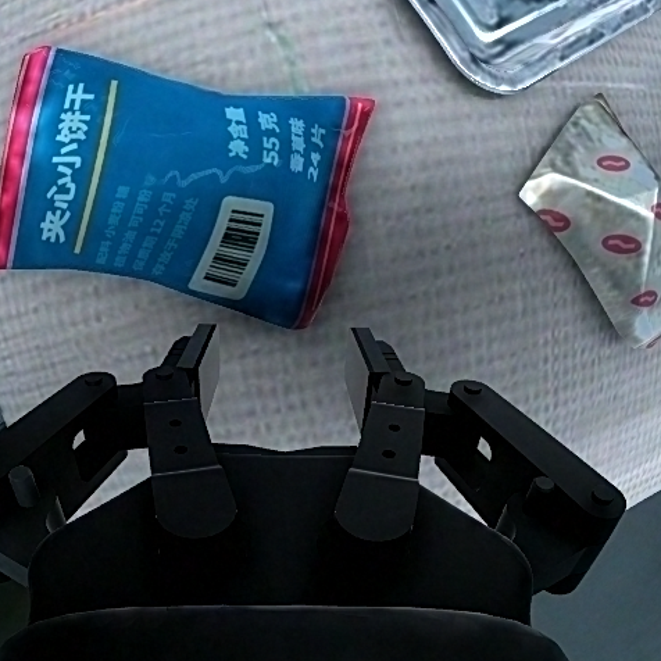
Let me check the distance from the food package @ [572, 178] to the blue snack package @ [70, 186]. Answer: Best guess: 25.5 centimeters.
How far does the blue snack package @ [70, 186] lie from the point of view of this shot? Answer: Around 16.4 centimeters.
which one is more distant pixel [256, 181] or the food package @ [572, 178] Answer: I think the food package @ [572, 178].
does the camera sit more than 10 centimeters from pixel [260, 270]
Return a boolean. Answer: True
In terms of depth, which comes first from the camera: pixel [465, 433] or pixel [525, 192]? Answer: Pixel [465, 433], it seems.
